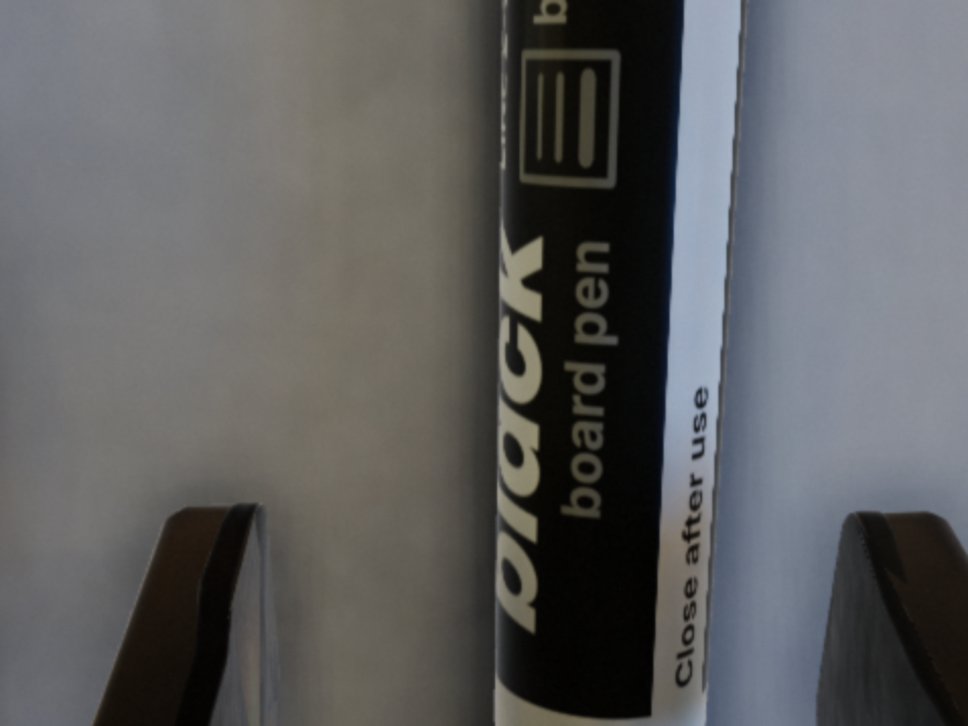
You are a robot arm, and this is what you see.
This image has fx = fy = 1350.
(1) Is the gripper pointing at the spot at (368, 374) tightly enough, meaning within 3 cm? Format: JSON
Solution: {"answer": true}
(2) Does the robot need to move its hand up or down, as its camera sees things, to point at the spot at (733, 9)? Format: JSON
Solution: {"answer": "up"}
(3) Looking at this frame, should the TCP go left to align with the spot at (733, 9)? Format: JSON
Solution: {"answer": false}
(4) With 0.9 cm more along my pointing direction, would I still be short of the spot at (368, 374)? Format: JSON
Solution: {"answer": true}
